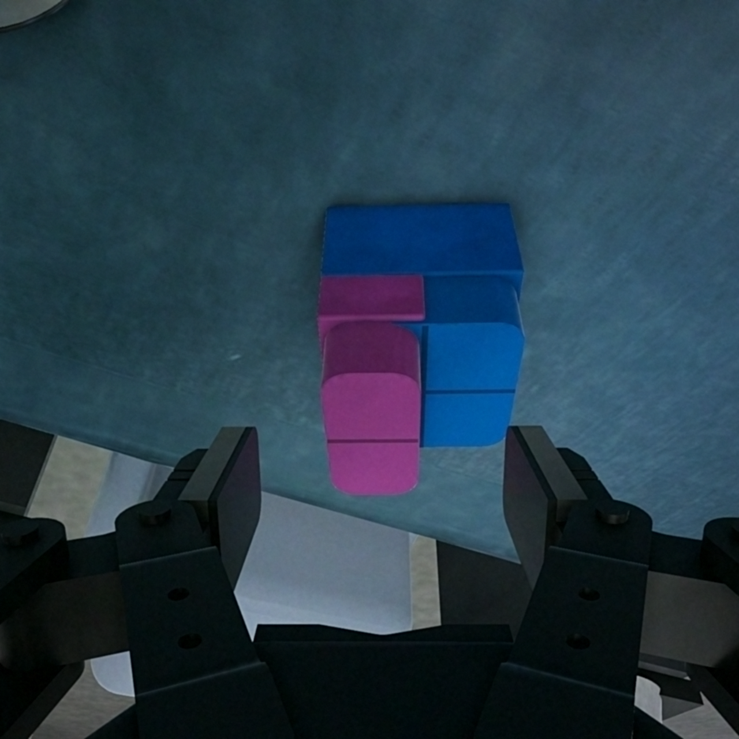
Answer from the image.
| point (335, 146) distance from viewpoint | 9.0 in |
| point (731, 355) rearward offset from the blue block at (487, 325) | 3.6 in |
| point (267, 230) camera depth | 10.0 in |
| the pink block at (376, 426) observed depth | 8.3 in |
